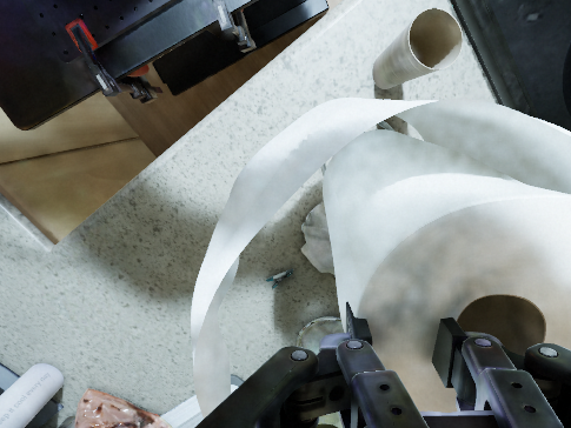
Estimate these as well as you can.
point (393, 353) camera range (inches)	5.6
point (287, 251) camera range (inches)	27.2
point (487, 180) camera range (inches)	6.0
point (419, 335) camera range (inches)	5.4
